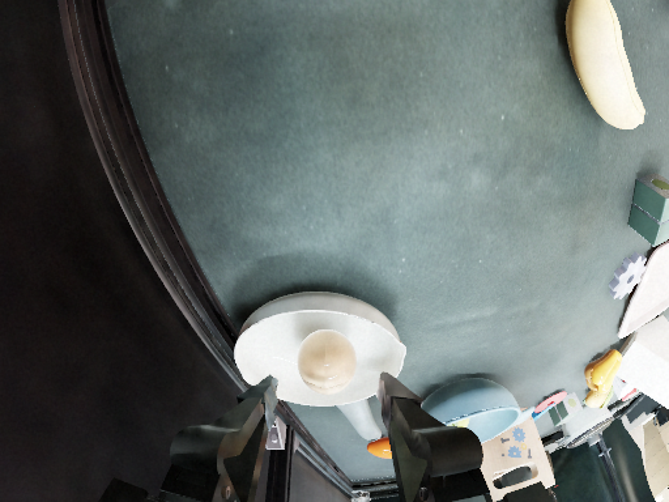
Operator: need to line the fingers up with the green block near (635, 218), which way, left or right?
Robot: Right.
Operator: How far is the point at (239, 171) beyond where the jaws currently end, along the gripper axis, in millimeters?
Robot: About 18 millimeters.
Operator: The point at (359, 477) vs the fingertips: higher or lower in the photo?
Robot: Lower.
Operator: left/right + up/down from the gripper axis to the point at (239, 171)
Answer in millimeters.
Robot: 47 millimeters left, 115 millimeters up.
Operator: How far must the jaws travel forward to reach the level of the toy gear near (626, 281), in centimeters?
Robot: About 4.3 centimeters.
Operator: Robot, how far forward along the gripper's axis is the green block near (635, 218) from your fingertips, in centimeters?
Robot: About 1.7 centimeters.
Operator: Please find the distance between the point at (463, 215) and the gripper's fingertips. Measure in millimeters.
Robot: About 125 millimeters.
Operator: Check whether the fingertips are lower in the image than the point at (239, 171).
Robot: Yes.
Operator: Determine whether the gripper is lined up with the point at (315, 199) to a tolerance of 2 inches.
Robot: No.
